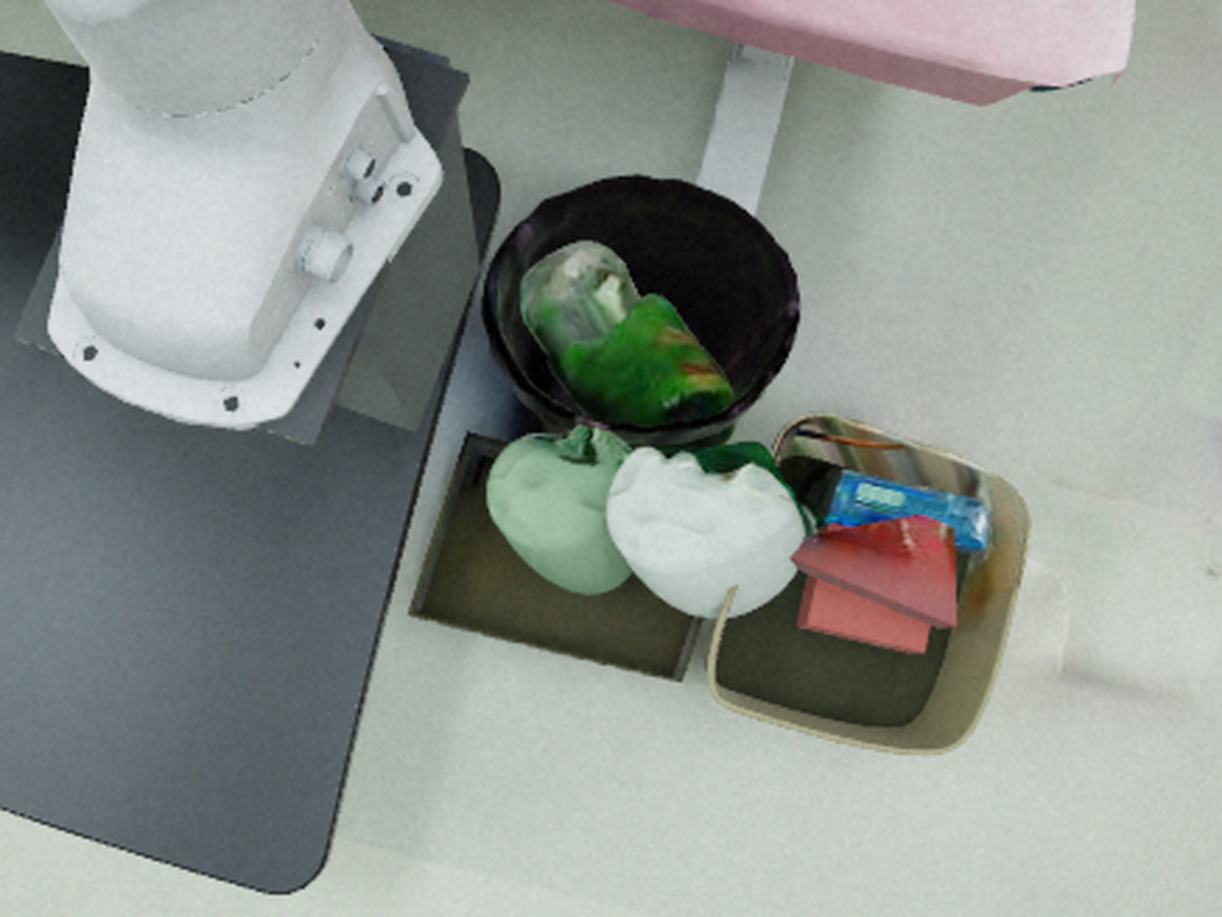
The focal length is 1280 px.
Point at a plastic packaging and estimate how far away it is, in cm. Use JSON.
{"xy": [588, 269], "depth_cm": 108.0}
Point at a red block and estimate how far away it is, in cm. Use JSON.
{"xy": [862, 566], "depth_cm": 109.4}
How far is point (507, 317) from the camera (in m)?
1.124
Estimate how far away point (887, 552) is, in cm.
109.8
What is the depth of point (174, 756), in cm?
107.7
